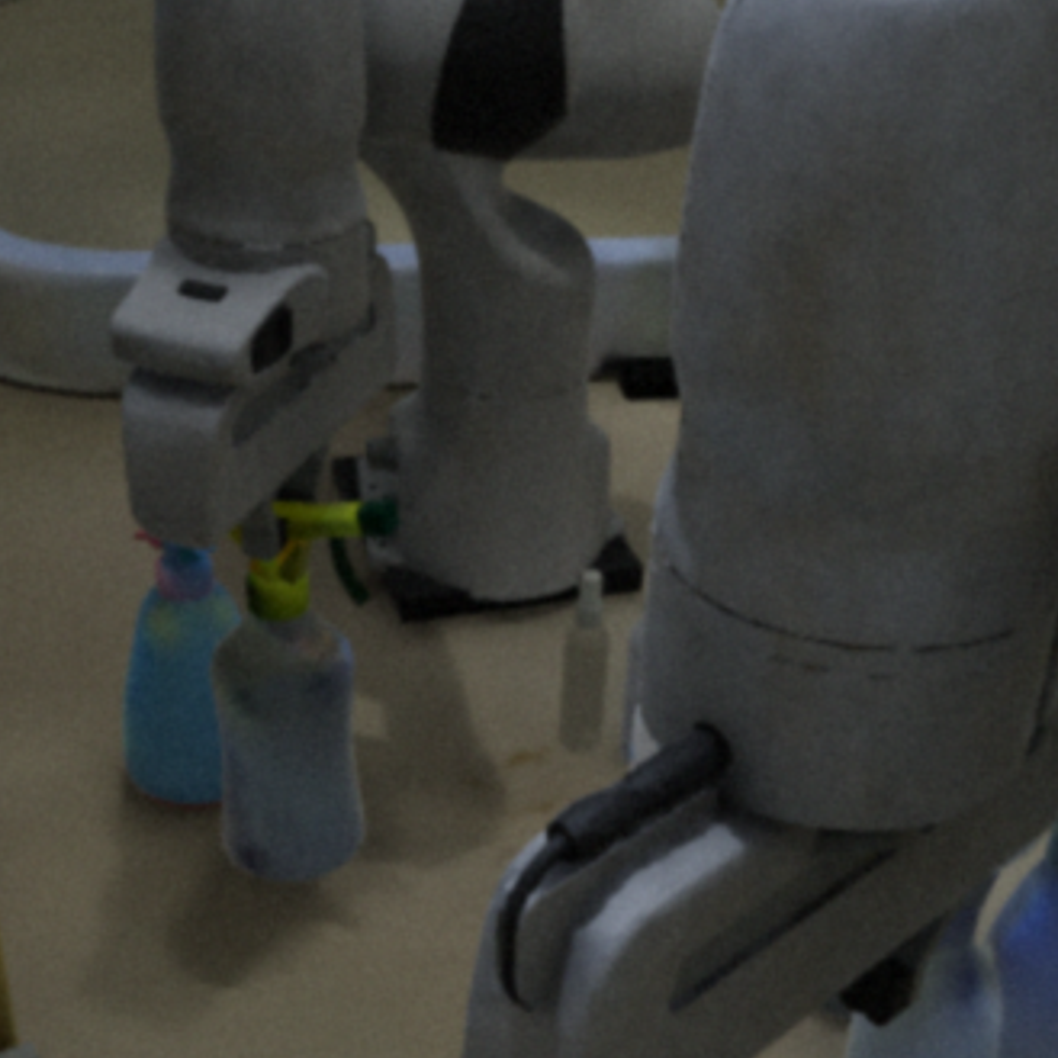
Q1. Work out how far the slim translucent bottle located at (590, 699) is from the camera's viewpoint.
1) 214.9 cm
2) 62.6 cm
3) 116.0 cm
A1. 3)

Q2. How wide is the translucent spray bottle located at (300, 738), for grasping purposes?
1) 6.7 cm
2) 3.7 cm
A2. 1)

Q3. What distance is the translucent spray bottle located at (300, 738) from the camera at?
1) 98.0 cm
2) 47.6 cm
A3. 1)

